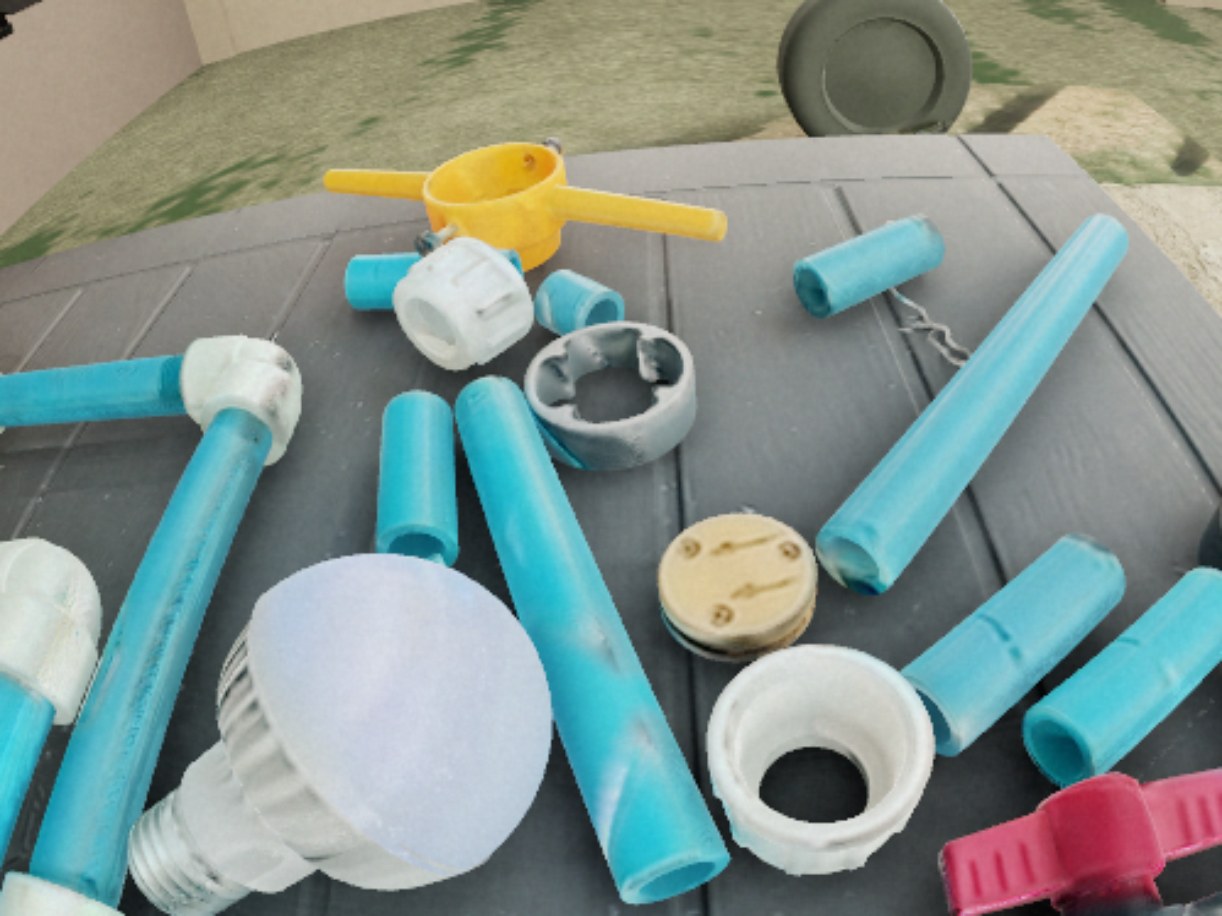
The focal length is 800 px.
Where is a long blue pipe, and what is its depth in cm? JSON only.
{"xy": [1034, 329], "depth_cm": 22.4}
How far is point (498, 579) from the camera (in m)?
0.199
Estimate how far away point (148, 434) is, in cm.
25.5
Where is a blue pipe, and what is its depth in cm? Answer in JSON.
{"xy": [601, 743], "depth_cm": 14.2}
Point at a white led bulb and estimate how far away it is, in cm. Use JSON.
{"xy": [405, 777], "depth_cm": 10.7}
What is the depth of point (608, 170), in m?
0.375
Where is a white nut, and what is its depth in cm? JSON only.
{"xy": [478, 287], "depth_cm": 24.1}
